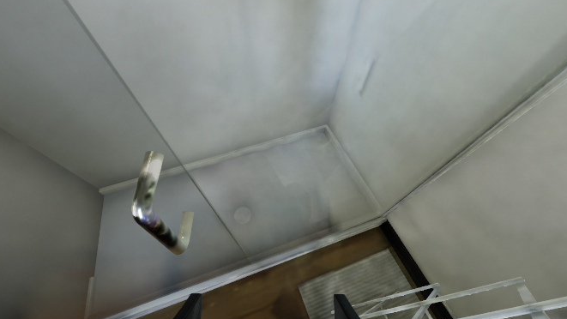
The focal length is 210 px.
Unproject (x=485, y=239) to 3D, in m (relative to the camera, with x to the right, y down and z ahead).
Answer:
(0.665, 0.265, 0.786)

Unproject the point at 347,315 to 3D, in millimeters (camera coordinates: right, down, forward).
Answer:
(33, 84, 123)

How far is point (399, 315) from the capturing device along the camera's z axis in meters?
1.128

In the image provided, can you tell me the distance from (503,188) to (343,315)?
81.8 centimetres

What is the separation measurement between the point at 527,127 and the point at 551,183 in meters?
0.147

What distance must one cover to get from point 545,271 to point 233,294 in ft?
3.816

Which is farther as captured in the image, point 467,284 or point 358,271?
point 358,271

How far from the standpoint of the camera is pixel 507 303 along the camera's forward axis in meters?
0.788

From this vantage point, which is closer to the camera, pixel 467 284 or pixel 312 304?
pixel 467 284

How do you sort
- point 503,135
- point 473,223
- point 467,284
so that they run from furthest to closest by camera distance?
point 467,284
point 473,223
point 503,135

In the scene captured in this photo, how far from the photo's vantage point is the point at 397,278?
3.982ft

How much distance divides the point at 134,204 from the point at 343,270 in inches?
48.34

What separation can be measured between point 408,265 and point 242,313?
0.898 meters

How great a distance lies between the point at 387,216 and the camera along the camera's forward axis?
127.3cm

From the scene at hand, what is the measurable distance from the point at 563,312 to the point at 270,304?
993 millimetres

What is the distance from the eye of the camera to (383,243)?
131.3 centimetres

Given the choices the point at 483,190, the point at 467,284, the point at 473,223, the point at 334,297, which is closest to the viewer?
the point at 334,297

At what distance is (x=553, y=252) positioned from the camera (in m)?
0.626

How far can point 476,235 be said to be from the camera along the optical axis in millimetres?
810

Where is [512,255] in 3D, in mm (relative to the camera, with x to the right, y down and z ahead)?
(687, 290, 723)

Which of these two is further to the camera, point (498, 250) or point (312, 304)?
point (312, 304)

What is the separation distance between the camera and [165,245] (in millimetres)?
313

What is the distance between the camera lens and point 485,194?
736 millimetres
